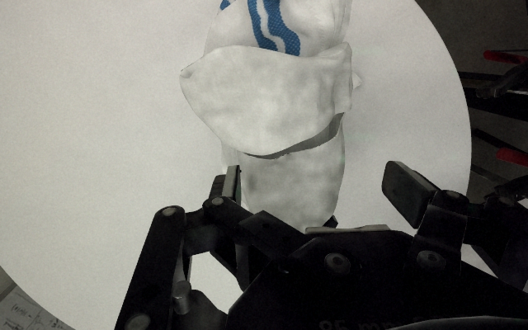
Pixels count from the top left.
Query: Is the surface at (x=370, y=55) less than 50 cm from where the fingers end? Yes or no?
Result: Yes.
Query: In the image, to point at the surface at (x=110, y=51), up or down for the end effector?
Result: Up.
Query: Where is the surface at (x=110, y=51) left-right relative to the gripper fingers, and how far?
Result: Left 23.4 cm.
